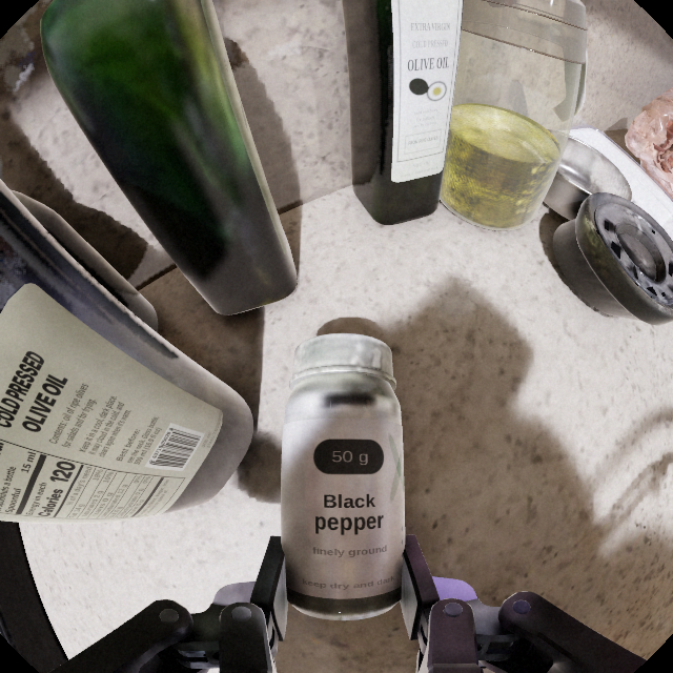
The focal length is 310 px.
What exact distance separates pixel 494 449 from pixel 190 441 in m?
0.149

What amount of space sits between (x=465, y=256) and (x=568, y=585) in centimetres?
22.9

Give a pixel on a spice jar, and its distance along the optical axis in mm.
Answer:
[342, 460], 89 mm

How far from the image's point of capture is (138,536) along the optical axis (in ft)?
0.457

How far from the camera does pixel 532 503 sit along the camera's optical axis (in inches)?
5.09

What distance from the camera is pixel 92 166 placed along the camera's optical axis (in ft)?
0.411

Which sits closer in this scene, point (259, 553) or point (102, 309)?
point (102, 309)

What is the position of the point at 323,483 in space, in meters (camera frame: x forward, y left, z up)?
(0.087, 0.004, -0.045)

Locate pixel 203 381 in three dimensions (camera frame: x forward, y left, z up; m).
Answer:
(0.112, 0.052, -0.017)

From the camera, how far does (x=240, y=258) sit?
0.489ft

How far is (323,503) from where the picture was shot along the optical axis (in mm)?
85

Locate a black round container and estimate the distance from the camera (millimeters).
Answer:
[608,238], 132 millimeters

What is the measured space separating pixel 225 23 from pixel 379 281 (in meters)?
0.187

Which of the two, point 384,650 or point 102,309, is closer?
point 102,309

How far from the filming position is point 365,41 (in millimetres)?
104

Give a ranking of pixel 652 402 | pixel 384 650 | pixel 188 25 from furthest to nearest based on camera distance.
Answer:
pixel 652 402
pixel 384 650
pixel 188 25

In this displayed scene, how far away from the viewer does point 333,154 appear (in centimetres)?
21.0

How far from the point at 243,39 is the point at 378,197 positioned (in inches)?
5.37

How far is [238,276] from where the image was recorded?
0.161 metres

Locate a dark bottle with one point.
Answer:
(402, 90)
